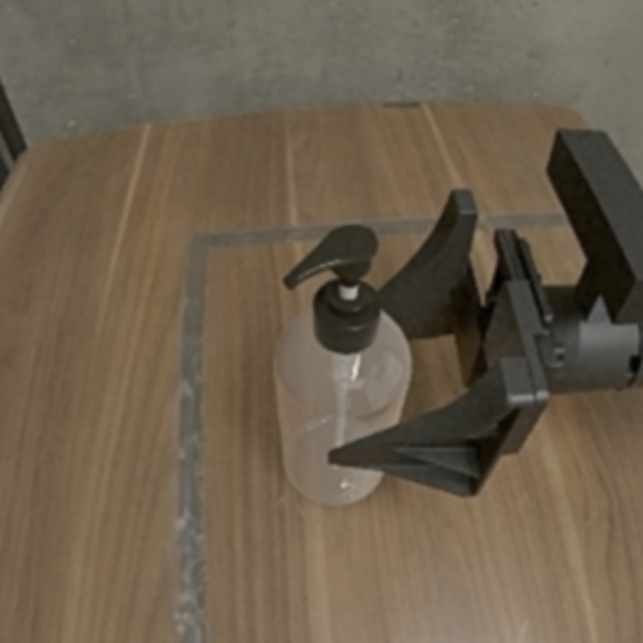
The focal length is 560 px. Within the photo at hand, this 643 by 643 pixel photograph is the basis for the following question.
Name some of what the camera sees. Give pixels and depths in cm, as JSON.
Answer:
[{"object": "clear dispenser bottle", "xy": [314, 384], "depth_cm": 25.8}]

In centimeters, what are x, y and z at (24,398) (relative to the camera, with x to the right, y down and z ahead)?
(-24.3, 6.2, 41.4)

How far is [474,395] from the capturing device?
226mm

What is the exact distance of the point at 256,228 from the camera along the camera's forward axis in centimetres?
52.7

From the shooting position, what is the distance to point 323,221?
53.1 cm

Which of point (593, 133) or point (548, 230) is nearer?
point (593, 133)

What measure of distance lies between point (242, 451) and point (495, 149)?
0.443 meters

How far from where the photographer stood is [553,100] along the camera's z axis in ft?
2.210

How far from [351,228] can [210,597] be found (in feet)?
0.821

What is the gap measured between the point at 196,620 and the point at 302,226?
35.6 centimetres

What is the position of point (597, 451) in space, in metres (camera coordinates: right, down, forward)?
(0.209, 0.096, 0.383)

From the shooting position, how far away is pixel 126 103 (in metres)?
0.635

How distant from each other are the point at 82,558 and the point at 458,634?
254mm

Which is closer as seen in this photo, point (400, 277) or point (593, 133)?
point (593, 133)

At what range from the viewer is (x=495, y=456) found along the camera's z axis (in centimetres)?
23.6

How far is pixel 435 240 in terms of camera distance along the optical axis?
28.8 cm

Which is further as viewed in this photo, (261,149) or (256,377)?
(261,149)

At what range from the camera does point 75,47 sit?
22.19 inches
